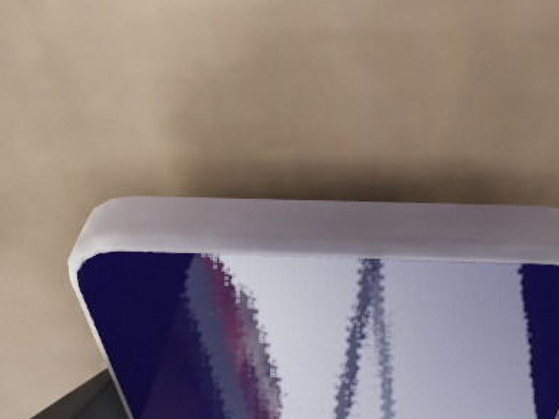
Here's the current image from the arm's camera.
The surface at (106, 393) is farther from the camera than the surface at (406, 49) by 26 millimetres.
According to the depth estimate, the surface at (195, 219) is 85 millimetres from the camera.
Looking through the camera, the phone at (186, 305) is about 91 millimetres away.
